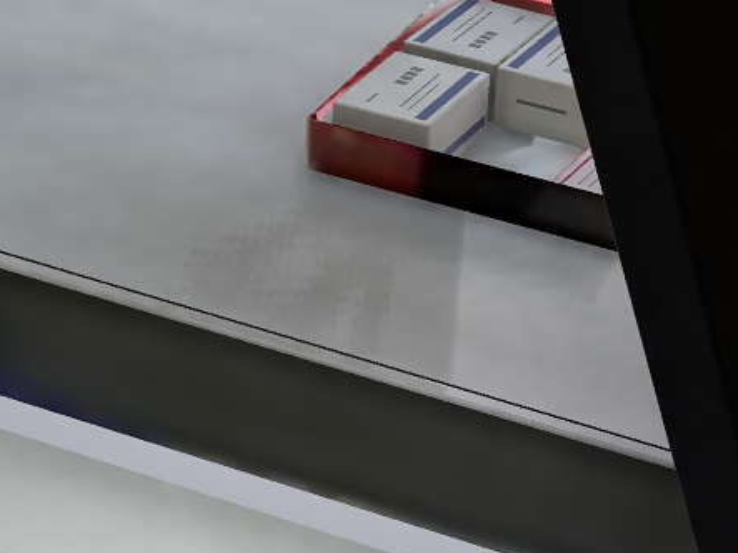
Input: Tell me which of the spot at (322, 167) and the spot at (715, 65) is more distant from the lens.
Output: the spot at (322, 167)
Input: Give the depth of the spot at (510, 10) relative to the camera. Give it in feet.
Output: 4.8 ft
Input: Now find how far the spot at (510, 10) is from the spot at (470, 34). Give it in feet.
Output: 0.1 ft
